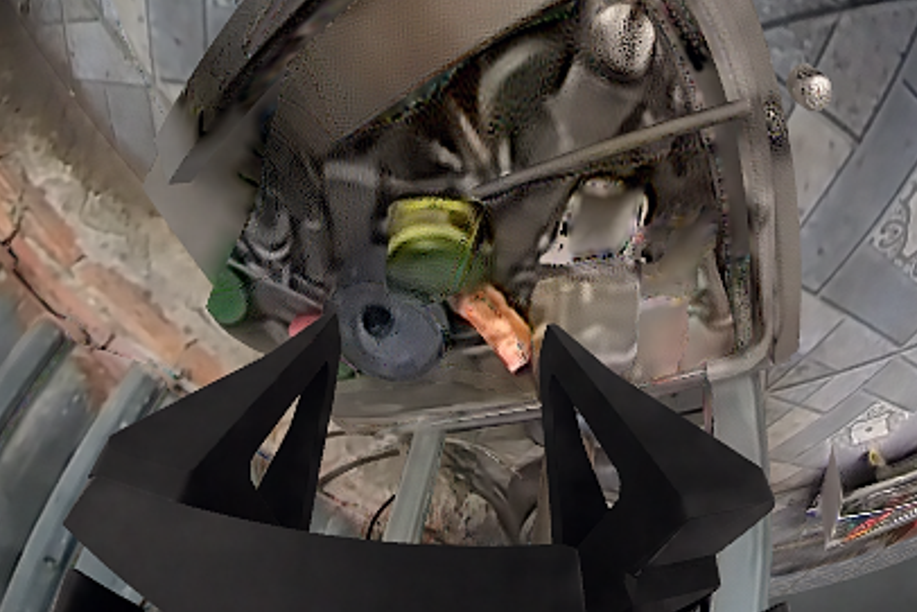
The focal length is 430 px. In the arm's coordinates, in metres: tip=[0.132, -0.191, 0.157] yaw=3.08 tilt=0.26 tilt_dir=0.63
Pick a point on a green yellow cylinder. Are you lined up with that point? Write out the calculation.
Green yellow cylinder: at (428, 260)
Going straight down, the gripper lands at: (489, 173)
Offset right in the picture: about -0.017 m
Offset up in the picture: about -0.017 m
Picture right, in the arm's axes = (cos(yaw), sin(yaw)) = (cos(3.08), sin(3.08)) = (-0.998, 0.062)
Picture up, in the arm's axes = (-sin(yaw), cos(yaw)) = (-0.062, -0.998)
Move = offset right * picture right + offset up * picture up = -0.017 * (-0.998, 0.062) + (-0.017) * (-0.062, -0.998) = (0.018, 0.016) m
Target = tip + move = (0.132, -0.191) + (0.018, 0.016) = (0.150, -0.175) m
Length of the move = sqrt(0.018^2 + 0.016^2) = 0.024 m
Lined up (within 0.02 m)? 0.024 >= 0.02, so no
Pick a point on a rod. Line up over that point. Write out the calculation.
Rod: at (719, 118)
Going straight down, the gripper lands at: (489, 173)
Offset right in the picture: about 0.073 m
Offset up in the picture: about 0.062 m
Picture right, in the arm's axes = (cos(yaw), sin(yaw)) = (cos(3.08), sin(3.08)) = (-0.998, 0.062)
Picture up, in the arm's axes = (-sin(yaw), cos(yaw)) = (-0.062, -0.998)
Move = offset right * picture right + offset up * picture up = 0.073 * (-0.998, 0.062) + 0.062 * (-0.062, -0.998) = (-0.077, -0.057) m
Target = tip + move = (0.132, -0.191) + (-0.077, -0.057) = (0.055, -0.248) m
Length of the move = sqrt((-0.077)^2 + (-0.057)^2) = 0.096 m
Already lined up (within 0.02 m)? 0.096 >= 0.02, so no
